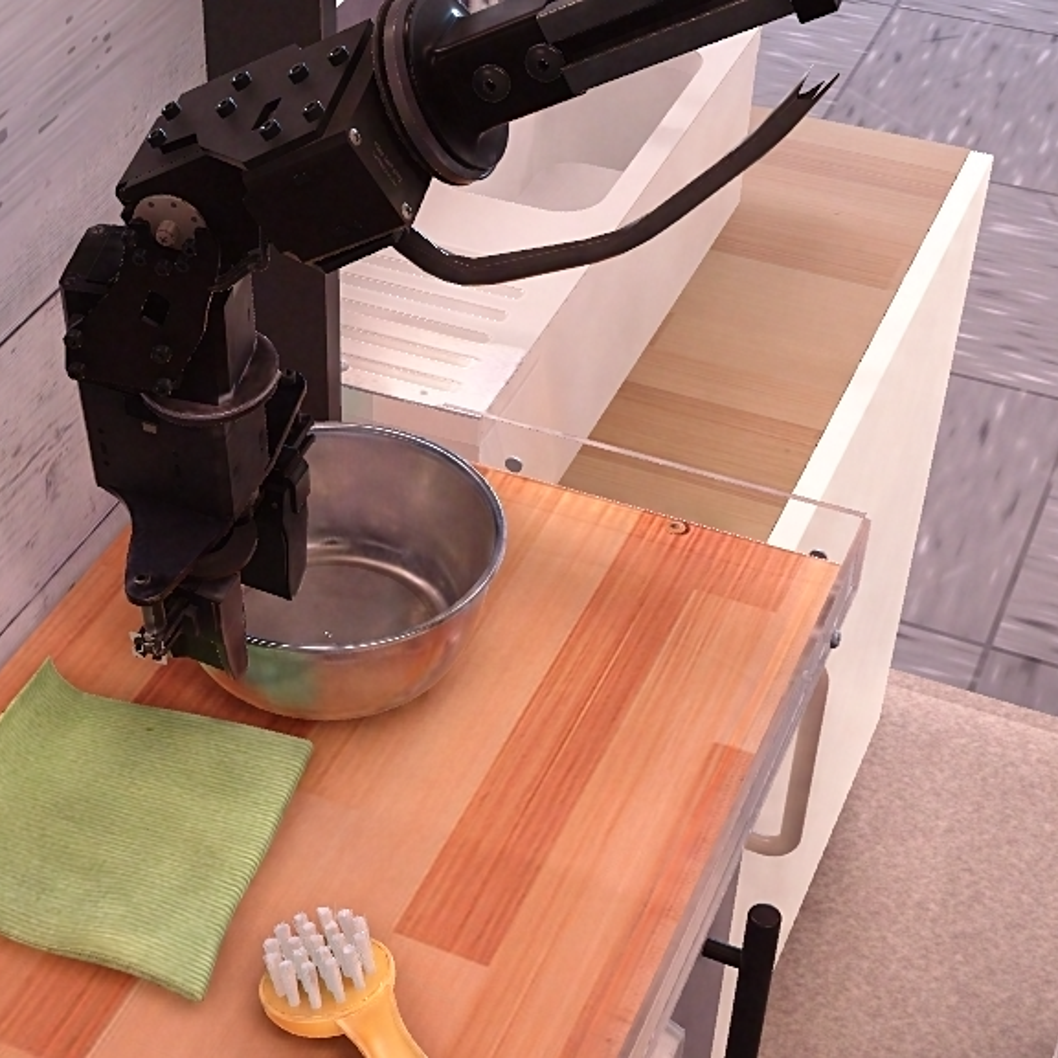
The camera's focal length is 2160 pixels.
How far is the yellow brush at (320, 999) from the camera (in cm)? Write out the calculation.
Real span ≈ 3.7 cm
Edge pixels: (270, 1017), (394, 973)
Apparent span = √((394 − 270)² + (1017 − 973)²) = 132 px
Depth = focal length × real span / apparent span = 2160 × 3.7 / 132 = 60.5 cm
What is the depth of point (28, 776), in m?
0.685
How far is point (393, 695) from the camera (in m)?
0.693
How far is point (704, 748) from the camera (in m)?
0.691
